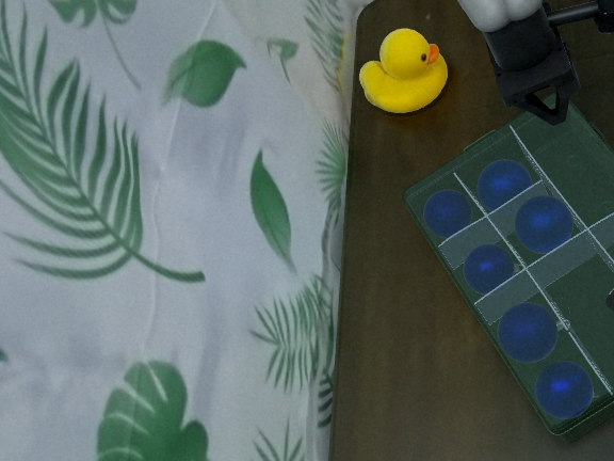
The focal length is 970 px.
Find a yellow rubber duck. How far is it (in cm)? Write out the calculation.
Pixel: (406, 81)
Edge pixels: (379, 107), (429, 43)
Size in the image = √((429 − 379)² + (107 − 43)²) = 81 px
Actual size ≈ 9.1 cm
Depth = focal length × actual size ÷ size in the image = 970 × 9.1 ÷ 81 = 109.0 cm
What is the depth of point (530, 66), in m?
0.853
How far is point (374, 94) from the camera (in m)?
1.092
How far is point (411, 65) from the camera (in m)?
1.056
